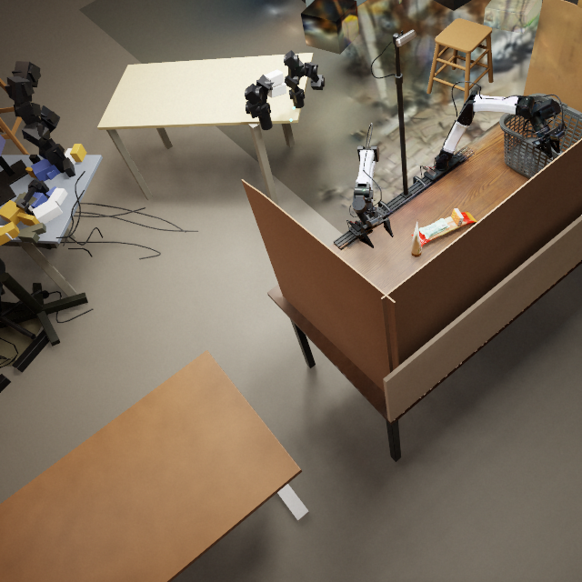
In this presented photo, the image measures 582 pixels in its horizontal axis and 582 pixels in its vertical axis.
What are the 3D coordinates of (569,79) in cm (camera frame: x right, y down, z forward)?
(129.8, -98.4, 265.4)

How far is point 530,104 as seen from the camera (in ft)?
7.917

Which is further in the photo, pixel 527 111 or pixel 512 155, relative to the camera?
pixel 512 155

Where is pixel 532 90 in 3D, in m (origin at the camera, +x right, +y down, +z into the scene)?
(1.226, -1.019, 2.895)

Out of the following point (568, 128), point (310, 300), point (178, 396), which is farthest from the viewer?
point (568, 128)

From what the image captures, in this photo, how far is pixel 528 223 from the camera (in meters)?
2.010

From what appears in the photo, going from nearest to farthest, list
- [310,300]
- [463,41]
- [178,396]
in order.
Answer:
[310,300], [178,396], [463,41]

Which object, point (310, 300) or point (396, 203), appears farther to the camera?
point (396, 203)

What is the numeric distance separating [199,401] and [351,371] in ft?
2.212

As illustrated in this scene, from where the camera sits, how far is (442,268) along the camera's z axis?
1.787 metres

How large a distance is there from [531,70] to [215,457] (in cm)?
237.6

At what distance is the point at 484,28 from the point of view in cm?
399.1

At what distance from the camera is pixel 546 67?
2.736 m

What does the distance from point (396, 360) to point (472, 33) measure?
301.3cm

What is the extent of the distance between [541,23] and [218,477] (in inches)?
97.09

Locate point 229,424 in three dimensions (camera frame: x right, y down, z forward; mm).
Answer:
(-259, 562, 2405)

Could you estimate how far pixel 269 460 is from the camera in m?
2.287

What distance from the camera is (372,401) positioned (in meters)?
2.338

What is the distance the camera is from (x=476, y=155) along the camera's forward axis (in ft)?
9.733

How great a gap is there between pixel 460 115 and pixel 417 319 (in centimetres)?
114.4

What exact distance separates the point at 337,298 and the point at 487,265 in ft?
1.772

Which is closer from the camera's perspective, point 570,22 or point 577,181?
point 577,181

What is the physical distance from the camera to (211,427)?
241.2 cm
